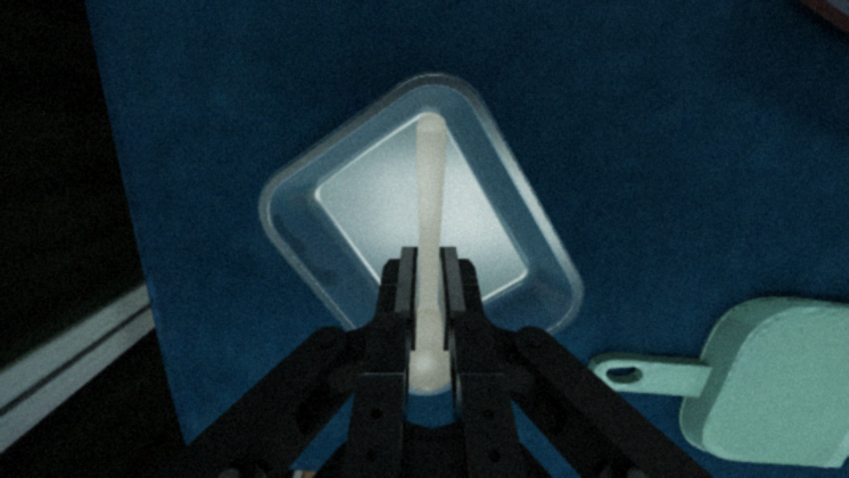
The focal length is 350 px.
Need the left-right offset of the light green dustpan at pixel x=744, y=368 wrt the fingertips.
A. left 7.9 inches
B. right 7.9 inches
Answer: B.
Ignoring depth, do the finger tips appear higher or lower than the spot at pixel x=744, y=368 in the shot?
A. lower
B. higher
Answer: B.
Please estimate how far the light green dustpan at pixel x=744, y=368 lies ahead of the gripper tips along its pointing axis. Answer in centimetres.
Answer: 2.0 centimetres.
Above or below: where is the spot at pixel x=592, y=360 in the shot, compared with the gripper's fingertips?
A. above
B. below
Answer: B.
